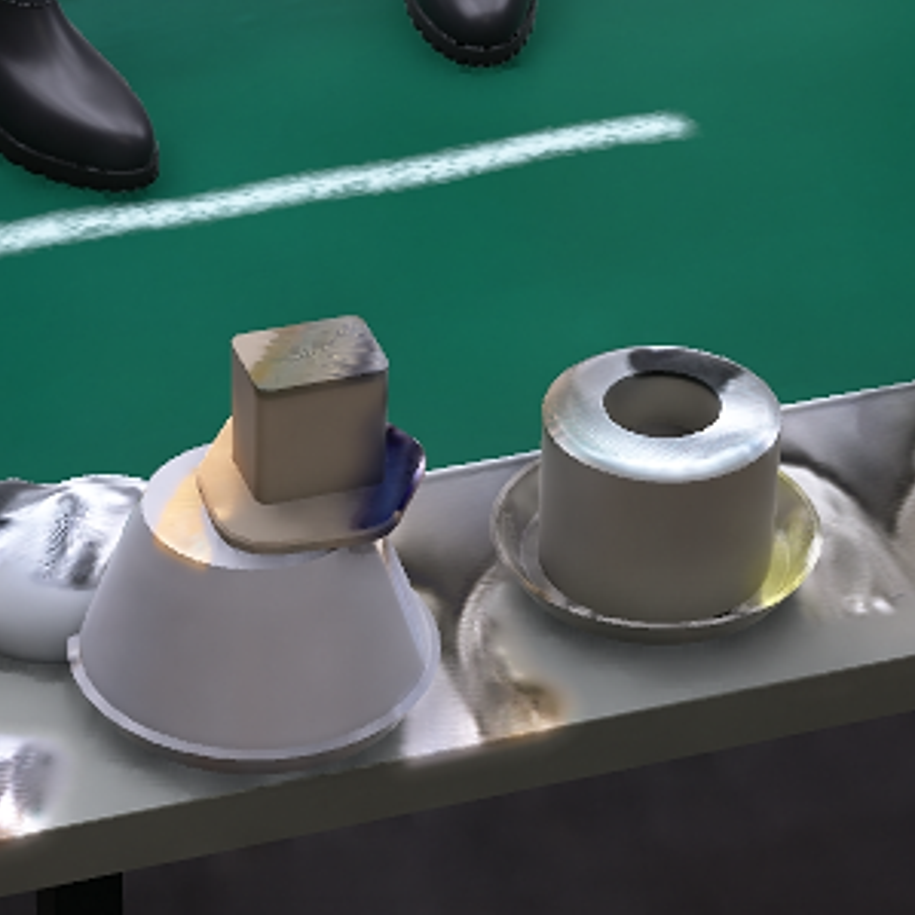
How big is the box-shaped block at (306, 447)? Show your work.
Real span: about 12.5 cm
Endpoints: (287, 327), (324, 550)
Span in the image = sqrt((324 - 287)^2 + (550 - 327)^2) = 226 px
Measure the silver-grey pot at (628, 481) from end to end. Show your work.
Real span: about 17.8 cm
Endpoints: (604, 635), (736, 364)
Span in the image = sqrt((736 - 604)^2 + (635 - 364)^2) = 301 px
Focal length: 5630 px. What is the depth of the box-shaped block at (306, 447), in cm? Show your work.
Depth = focal length * real span / span in the image = 5630 * 12.5 / 226 = 311.4 cm
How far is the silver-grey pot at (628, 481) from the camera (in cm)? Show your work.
Depth = focal length * real span / span in the image = 5630 * 17.8 / 301 = 332.9 cm
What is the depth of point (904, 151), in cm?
367.9
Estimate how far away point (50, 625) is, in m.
3.157
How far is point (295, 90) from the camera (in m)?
3.723
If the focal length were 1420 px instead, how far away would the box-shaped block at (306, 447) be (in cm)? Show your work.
Depth = focal length * real span / span in the image = 1420 * 12.5 / 226 = 78.5 cm
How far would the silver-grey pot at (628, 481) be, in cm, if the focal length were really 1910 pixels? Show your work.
Depth = focal length * real span / span in the image = 1910 * 17.8 / 301 = 113.0 cm
